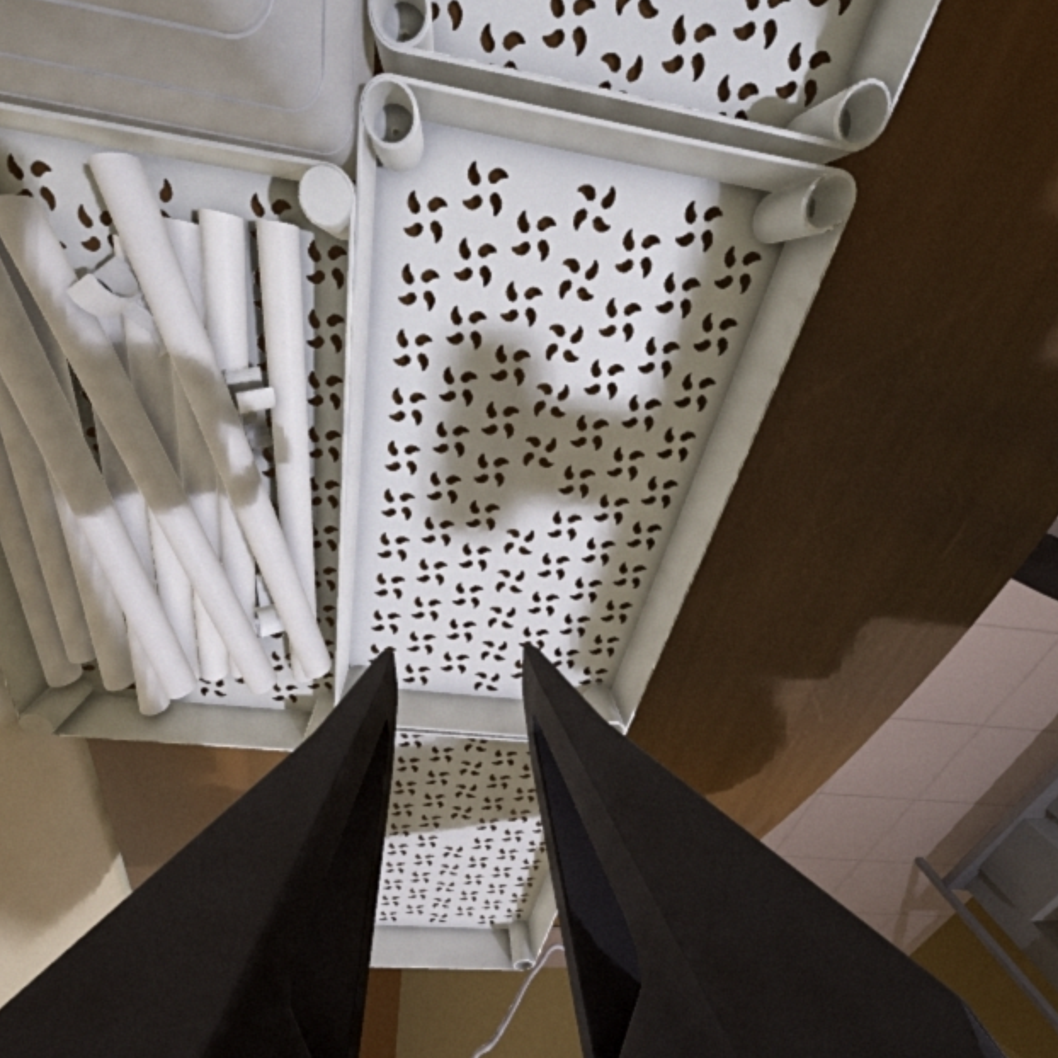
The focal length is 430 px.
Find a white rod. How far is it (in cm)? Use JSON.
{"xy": [290, 599], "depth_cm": 23.9}
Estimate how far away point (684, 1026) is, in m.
0.036
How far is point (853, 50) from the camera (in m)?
0.178
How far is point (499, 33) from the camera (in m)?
0.173
